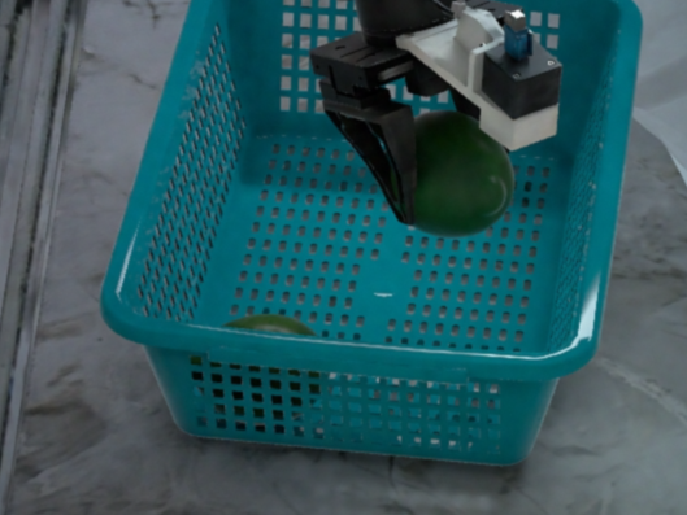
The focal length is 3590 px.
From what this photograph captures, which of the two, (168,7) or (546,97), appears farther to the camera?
(168,7)

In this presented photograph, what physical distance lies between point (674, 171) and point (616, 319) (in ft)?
0.467

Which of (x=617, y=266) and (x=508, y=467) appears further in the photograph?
(x=617, y=266)

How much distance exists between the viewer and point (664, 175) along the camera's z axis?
83.94 inches

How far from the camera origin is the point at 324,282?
2.056 m

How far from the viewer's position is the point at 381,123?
1.866m

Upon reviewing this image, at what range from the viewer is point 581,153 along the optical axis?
6.899ft

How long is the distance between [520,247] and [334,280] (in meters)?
0.112

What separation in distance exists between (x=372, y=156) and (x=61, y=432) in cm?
22.9

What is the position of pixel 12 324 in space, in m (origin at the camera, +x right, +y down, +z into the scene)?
(-0.188, 0.038, 2.046)

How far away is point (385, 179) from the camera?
6.293ft

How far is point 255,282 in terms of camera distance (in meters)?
2.056

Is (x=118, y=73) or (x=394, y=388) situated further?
(x=118, y=73)

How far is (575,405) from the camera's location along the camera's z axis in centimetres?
197.4

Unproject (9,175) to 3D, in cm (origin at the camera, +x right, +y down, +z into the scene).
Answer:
(-20.4, -5.0, 219.2)

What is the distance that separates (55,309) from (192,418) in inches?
5.73

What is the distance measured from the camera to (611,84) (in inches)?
79.76
